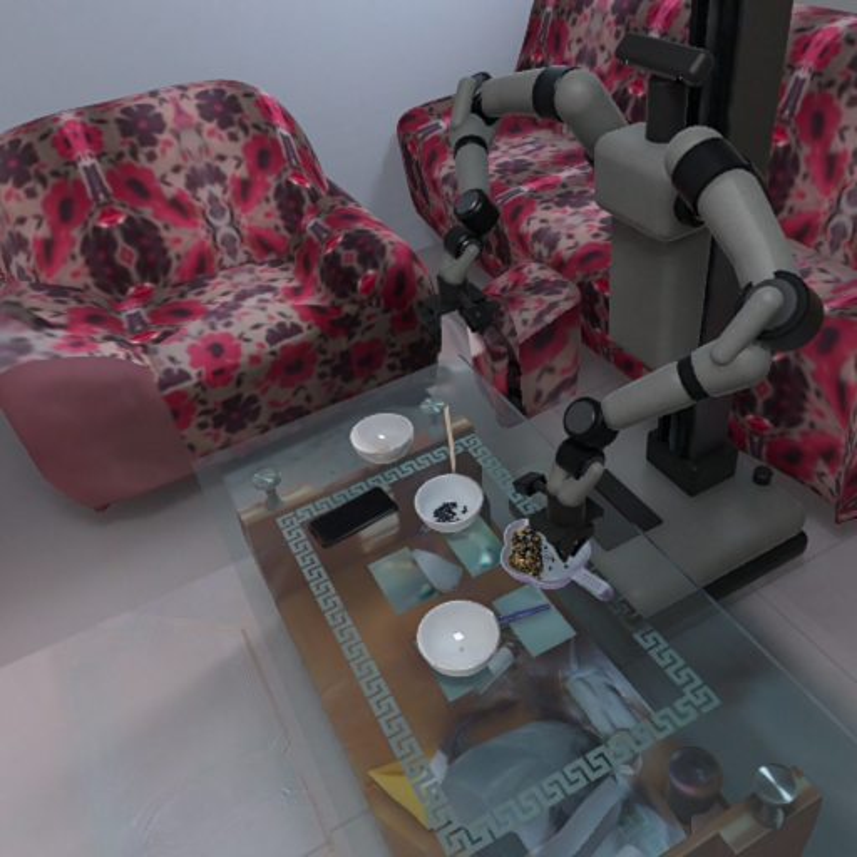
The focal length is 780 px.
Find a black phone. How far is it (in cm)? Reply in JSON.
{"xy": [322, 528], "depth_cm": 139.8}
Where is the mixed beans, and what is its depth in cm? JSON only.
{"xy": [526, 546], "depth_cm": 129.7}
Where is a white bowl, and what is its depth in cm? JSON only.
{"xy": [481, 628], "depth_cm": 118.3}
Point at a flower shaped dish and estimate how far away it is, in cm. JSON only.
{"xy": [590, 579], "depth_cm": 122.2}
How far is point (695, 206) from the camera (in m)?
1.040
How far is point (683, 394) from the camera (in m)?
1.003
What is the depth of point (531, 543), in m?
1.321
